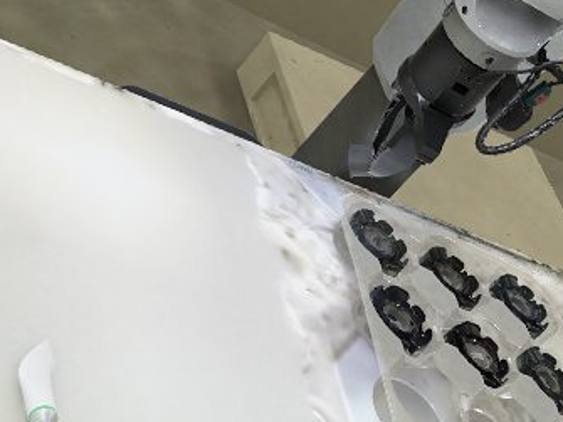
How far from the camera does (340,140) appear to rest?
5.391 ft

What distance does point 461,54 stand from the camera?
104.3cm

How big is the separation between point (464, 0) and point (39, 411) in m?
0.45

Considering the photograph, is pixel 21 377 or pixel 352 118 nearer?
pixel 21 377

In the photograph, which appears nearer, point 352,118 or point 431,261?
point 431,261

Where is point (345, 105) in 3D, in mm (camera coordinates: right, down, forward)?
(80, -133, 1658)

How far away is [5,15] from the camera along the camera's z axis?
2.97 meters

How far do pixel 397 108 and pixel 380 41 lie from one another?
1.505ft

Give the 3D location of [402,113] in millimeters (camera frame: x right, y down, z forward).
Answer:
(101, -81, 1097)

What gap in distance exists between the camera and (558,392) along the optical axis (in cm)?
149.7

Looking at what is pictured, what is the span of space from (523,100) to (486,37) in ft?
0.32

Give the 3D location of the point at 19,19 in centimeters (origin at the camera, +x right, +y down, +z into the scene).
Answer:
(-59.0, -43.2, 299.1)

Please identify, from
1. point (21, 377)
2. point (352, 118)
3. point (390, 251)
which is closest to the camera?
point (21, 377)

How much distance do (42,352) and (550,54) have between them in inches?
29.33

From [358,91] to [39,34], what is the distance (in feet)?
4.99

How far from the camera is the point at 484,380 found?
4.649ft

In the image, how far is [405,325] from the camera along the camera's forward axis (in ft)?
4.63

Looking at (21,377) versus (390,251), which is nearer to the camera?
(21,377)

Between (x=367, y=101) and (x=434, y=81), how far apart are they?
0.56 m

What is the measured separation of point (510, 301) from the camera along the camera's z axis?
157.3cm

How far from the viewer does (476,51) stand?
1.03 metres

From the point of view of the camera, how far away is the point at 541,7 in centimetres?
100.1

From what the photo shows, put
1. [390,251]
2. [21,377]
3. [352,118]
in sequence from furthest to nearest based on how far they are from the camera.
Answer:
[352,118], [390,251], [21,377]
